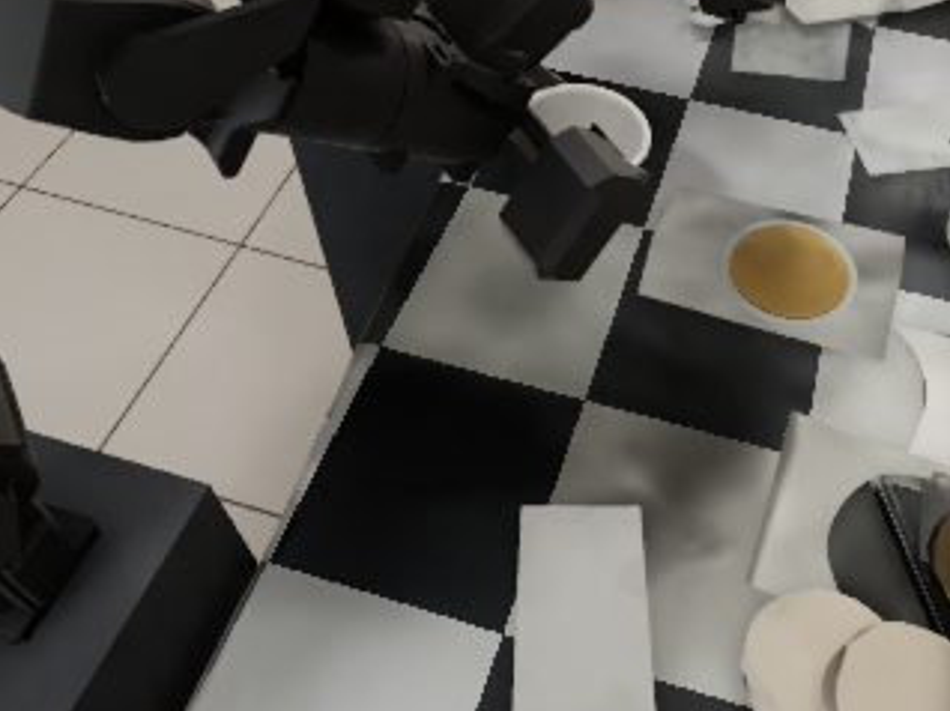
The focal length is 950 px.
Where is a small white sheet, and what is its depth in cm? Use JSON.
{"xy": [566, 607], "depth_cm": 47.5}
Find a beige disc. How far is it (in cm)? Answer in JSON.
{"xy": [781, 697], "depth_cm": 43.8}
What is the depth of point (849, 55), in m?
0.779
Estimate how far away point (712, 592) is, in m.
0.487
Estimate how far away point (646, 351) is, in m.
0.581
